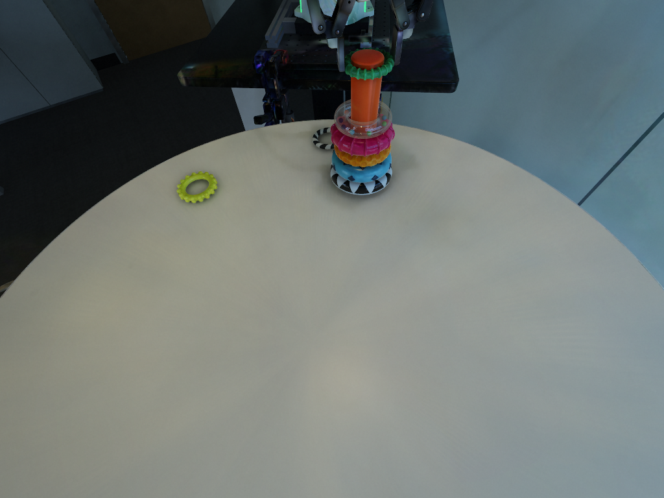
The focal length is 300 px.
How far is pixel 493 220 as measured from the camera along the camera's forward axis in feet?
1.50

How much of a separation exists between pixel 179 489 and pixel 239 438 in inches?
2.71

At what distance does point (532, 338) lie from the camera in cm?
36.1

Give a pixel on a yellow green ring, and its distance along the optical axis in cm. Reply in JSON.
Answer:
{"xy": [183, 194], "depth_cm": 50.8}

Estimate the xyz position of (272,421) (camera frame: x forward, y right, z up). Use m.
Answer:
(0.327, -0.065, -0.188)

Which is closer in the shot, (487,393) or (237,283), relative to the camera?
(487,393)

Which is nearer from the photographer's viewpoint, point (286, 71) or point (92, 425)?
point (92, 425)

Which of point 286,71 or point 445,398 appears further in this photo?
point 286,71

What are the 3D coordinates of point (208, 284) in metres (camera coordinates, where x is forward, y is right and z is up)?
(0.423, -0.174, -0.051)

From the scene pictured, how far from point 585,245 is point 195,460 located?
22.13 inches

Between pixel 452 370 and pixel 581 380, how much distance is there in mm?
139

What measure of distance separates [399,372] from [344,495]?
12.9 centimetres

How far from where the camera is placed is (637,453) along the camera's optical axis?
0.29 m

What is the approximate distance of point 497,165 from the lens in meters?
0.52

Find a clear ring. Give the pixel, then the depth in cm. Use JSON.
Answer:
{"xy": [371, 126], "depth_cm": 40.5}

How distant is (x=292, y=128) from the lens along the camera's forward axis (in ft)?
2.00

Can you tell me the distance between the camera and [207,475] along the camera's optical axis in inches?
11.95

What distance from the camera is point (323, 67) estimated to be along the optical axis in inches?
26.09

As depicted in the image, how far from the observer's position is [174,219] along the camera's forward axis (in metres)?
0.49
